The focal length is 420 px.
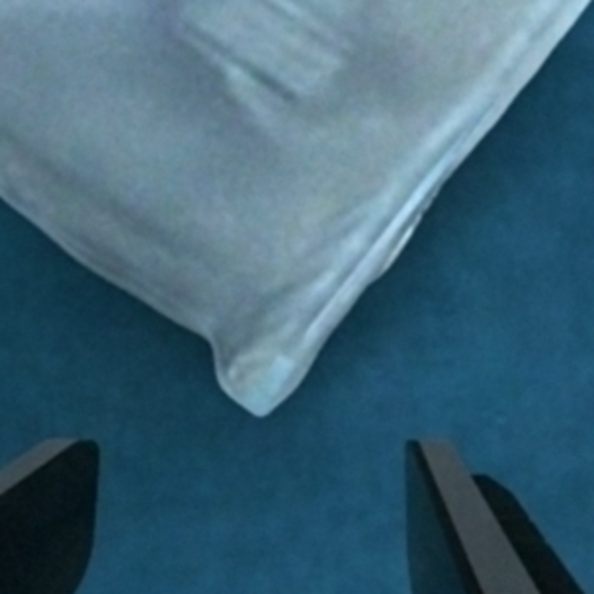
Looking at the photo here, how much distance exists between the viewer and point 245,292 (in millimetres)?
119

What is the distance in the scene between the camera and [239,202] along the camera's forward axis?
11.3cm

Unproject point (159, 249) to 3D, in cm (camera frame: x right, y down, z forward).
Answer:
(-3.5, -1.5, 11.7)

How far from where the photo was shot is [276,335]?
126mm

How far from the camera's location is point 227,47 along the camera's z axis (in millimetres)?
104

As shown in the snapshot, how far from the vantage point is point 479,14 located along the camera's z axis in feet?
0.332

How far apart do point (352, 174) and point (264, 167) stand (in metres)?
0.025

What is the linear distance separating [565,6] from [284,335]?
0.137 m

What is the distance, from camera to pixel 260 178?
112 millimetres

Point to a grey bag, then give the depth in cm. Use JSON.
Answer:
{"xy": [325, 0], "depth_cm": 10.1}

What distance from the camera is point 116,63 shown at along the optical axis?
10.8 cm

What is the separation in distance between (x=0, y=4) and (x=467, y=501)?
0.512 ft

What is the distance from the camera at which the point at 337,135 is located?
0.356ft

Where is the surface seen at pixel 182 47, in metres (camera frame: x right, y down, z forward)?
(-0.031, -0.070, 0.105)

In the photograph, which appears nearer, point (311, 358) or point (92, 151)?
point (92, 151)
